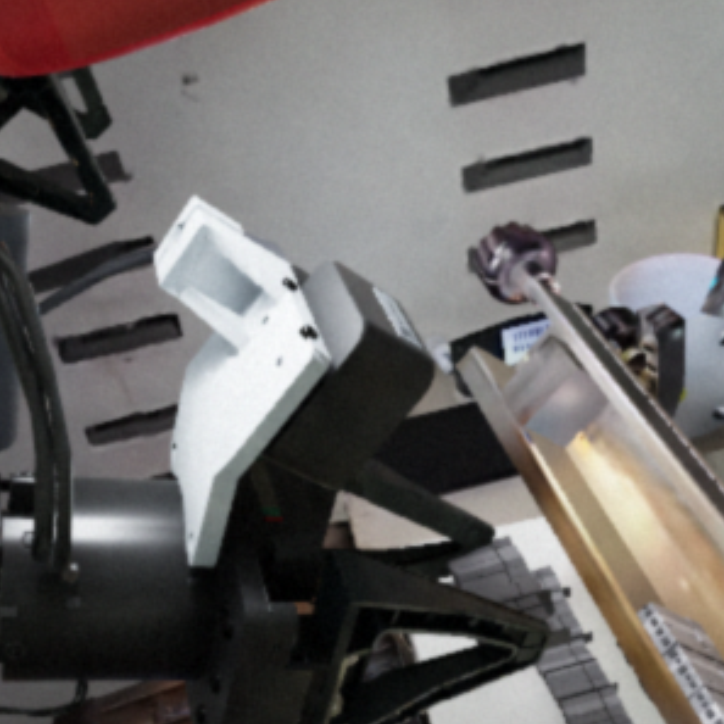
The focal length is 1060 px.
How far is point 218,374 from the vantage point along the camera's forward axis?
0.890 feet

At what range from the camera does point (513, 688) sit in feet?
1.45

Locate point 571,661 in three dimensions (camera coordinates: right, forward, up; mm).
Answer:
(88, 441, -126)

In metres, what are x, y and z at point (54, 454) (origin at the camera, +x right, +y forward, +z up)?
(-0.068, 0.232, -0.020)

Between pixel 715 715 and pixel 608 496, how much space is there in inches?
4.09

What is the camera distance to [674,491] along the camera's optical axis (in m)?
0.34

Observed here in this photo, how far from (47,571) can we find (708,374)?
1.699 feet

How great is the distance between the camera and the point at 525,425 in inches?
14.82

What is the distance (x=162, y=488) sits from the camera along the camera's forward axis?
28.7cm

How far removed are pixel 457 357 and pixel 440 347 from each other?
35mm

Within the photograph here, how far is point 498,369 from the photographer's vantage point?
1.358 ft

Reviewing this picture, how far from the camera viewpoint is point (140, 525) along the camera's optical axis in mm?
272

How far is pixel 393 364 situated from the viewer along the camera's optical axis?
0.24 metres

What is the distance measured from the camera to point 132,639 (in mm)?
267

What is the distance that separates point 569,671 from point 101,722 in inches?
22.90

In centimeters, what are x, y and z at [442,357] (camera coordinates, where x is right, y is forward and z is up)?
(5.9, 80.5, 0.3)
